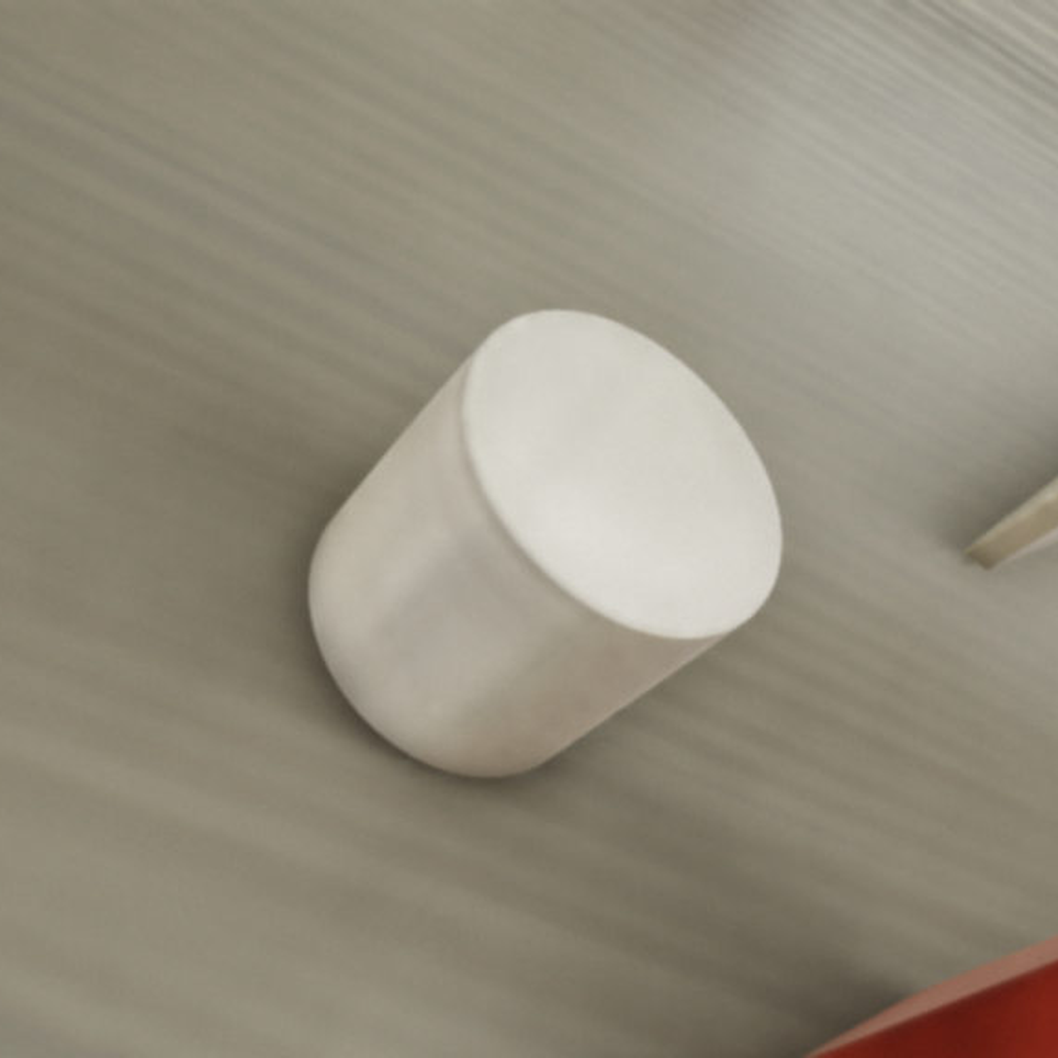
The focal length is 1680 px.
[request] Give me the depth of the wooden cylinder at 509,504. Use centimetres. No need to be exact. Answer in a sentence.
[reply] The camera is 12 centimetres from the wooden cylinder at 509,504.
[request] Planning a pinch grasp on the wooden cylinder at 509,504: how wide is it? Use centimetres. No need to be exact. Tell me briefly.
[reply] 3 centimetres, roughly.
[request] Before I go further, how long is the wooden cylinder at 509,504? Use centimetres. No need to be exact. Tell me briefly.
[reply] About 4 centimetres.
